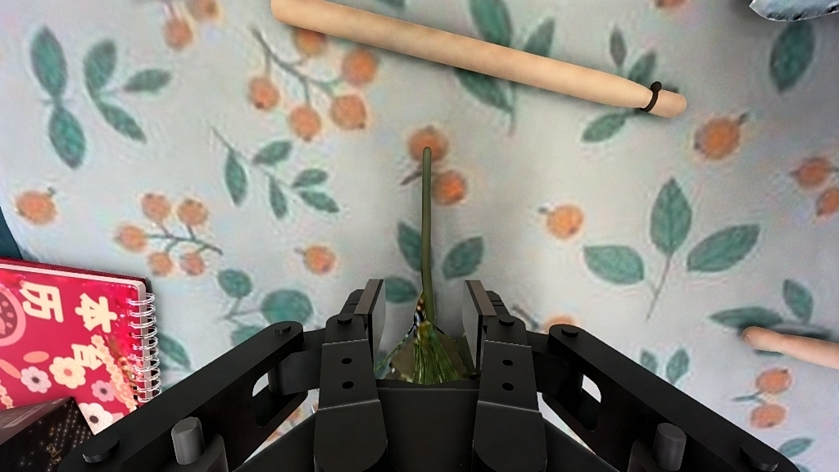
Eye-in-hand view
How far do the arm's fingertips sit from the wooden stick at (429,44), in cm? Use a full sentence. The separation between the fingertips and the wooden stick at (429,44) measures 13.7 cm.
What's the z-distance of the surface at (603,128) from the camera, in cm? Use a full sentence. The z-distance from the camera to the surface at (603,128) is 20.8 cm.
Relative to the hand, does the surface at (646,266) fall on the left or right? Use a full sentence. Relative to the end effector, the surface at (646,266) falls on the right.
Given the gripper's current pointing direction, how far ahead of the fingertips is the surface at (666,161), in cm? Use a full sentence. The surface at (666,161) lies ahead of the gripper tips, along the gripper axis, by 7.6 cm.
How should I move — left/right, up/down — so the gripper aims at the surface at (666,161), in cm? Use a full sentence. To face the surface at (666,161) head-on, the hand should translate 14.9 cm to the right and 5.9 cm up.
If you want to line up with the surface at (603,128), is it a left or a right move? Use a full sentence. From the hand's current position, the surface at (603,128) is to the right.
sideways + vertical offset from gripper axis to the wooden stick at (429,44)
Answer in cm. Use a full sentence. The alignment correction needed for the wooden stick at (429,44) in the end effector's frame is 0.3 cm to the right and 12.1 cm up.
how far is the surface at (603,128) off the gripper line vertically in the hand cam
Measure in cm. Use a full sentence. The up/down offset of the surface at (603,128) from the tool axis, in the tool frame, is 7.9 cm up.
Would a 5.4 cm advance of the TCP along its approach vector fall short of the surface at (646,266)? yep
